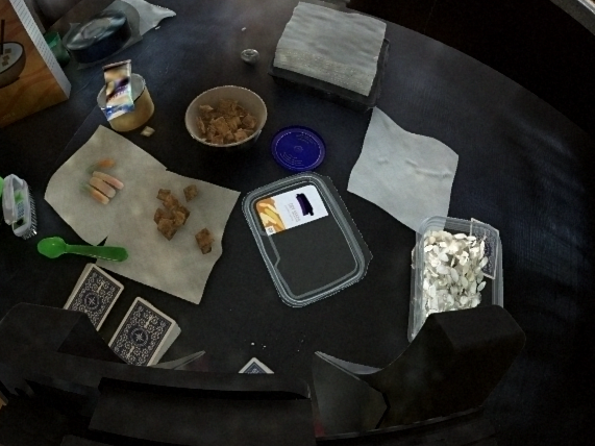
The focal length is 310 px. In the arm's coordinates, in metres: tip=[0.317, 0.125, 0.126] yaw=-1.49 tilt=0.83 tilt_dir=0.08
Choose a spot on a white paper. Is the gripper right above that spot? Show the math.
White paper: pixel (183, 265)
Where the gripper would land: (259, 349)
Offset right in the picture ≈ -0.100 m
Offset up in the picture ≈ 0.104 m
Picture right, in the arm's axes = (cos(yaw), sin(yaw)) = (cos(-1.49), sin(-1.49)) = (0.081, -0.997)
Picture up, in the arm's axes = (-sin(yaw), cos(yaw)) = (0.997, 0.081)
Move = offset right × picture right + offset up × picture up = -0.100 × (0.081, -0.997) + 0.104 × (0.997, 0.081) = (0.096, 0.108) m
Goal = tip + move = (0.317, 0.125) + (0.096, 0.108) = (0.413, 0.233) m
Distance to move = √(0.096² + 0.108²) = 0.144 m
Lined up (within 0.02 m)? 0.144 ≥ 0.02, so no
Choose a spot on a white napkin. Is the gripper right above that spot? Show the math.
White napkin: pixel (402, 166)
Where the gripper would land: (259, 349)
Offset right in the picture ≈ 0.224 m
Offset up in the picture ≈ 0.264 m
Picture right, in the arm's axes = (cos(yaw), sin(yaw)) = (cos(-1.49), sin(-1.49)) = (0.081, -0.997)
Picture up, in the arm's axes = (-sin(yaw), cos(yaw)) = (0.997, 0.081)
Move = offset right × picture right + offset up × picture up = 0.224 × (0.081, -0.997) + 0.264 × (0.997, 0.081) = (0.281, -0.202) m
Goal = tip + move = (0.317, 0.125) + (0.281, -0.202) = (0.598, -0.077) m
Distance to move = √(0.281² + (-0.202)²) = 0.346 m
Lined up (within 0.02 m)? 0.346 ≥ 0.02, so no
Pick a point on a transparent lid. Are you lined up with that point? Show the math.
Transparent lid: pixel (332, 258)
Where the gripper would land: (259, 349)
Offset right in the picture ≈ 0.094 m
Offset up in the picture ≈ 0.114 m
Picture right, in the arm's axes = (cos(yaw), sin(yaw)) = (cos(-1.49), sin(-1.49)) = (0.081, -0.997)
Picture up, in the arm's axes = (-sin(yaw), cos(yaw)) = (0.997, 0.081)
Move = offset right × picture right + offset up × picture up = 0.094 × (0.081, -0.997) + 0.114 × (0.997, 0.081) = (0.121, -0.084) m
Goal = tip + move = (0.317, 0.125) + (0.121, -0.084) = (0.438, 0.041) m
Distance to move = √(0.121² + (-0.084)²) = 0.147 m
Lined up (within 0.02 m)? 0.147 ≥ 0.02, so no
